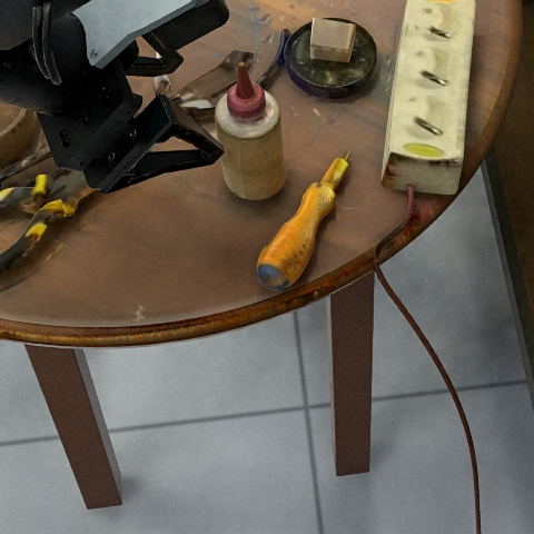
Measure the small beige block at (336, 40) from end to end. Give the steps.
True size ≈ 3.1 cm
Opposite edges: (310, 37), (353, 42)
Size in the image = √((353 − 310)² + (42 − 37)²) = 43 px
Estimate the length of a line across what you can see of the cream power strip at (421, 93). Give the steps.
True size ≈ 5.5 cm
Opposite edges: (391, 90), (468, 98)
Size in the image = √((468 − 391)² + (98 − 90)²) = 77 px
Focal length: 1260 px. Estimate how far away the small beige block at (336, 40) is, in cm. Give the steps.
Distance = focal length × true size / size in the image = 1260 × 3.1 / 43 = 90.8 cm
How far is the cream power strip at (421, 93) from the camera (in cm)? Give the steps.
Distance = focal length × true size / size in the image = 1260 × 5.5 / 77 = 90.0 cm
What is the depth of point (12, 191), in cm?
84.0
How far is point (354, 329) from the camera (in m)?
1.18
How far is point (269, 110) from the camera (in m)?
0.81
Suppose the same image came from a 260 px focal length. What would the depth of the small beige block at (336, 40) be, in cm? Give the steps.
Distance = focal length × true size / size in the image = 260 × 3.1 / 43 = 18.7 cm
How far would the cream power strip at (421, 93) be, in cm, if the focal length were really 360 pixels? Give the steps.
Distance = focal length × true size / size in the image = 360 × 5.5 / 77 = 25.7 cm
